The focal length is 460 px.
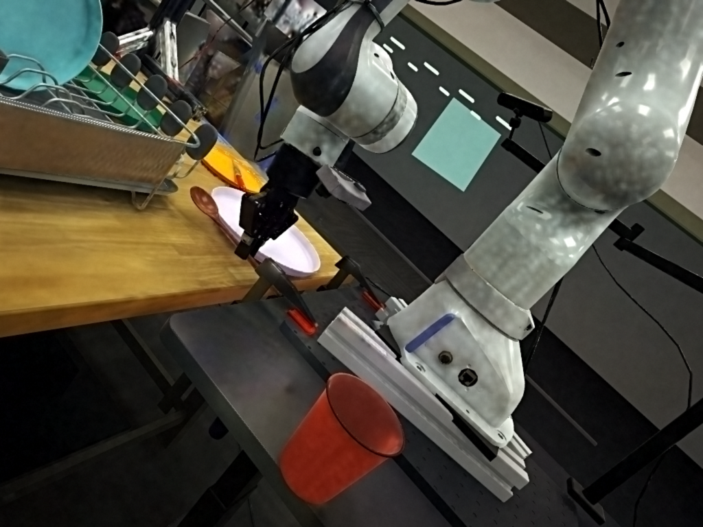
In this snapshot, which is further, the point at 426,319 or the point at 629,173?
the point at 426,319

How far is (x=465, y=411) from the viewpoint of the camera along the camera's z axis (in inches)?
21.89

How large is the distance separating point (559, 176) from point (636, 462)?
42.6cm

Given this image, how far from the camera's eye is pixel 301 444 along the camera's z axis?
0.36 m

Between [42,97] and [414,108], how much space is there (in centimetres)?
53.6

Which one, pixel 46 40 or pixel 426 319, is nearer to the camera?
pixel 426 319

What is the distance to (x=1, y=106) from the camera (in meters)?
0.40

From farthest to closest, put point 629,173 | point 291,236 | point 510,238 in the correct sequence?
point 291,236, point 510,238, point 629,173

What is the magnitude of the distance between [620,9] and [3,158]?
66.4 centimetres

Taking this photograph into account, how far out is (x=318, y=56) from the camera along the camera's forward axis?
501mm

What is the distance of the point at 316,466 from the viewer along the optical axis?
353 millimetres

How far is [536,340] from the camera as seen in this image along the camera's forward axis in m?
0.80

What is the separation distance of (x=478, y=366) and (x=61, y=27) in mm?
714

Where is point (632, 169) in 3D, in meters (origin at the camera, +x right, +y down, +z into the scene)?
(0.268, -0.089, 0.437)

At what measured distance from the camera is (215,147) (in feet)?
3.59

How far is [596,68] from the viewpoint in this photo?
52.2cm

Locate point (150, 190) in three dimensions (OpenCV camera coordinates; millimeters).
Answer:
(-284, -103, 647)
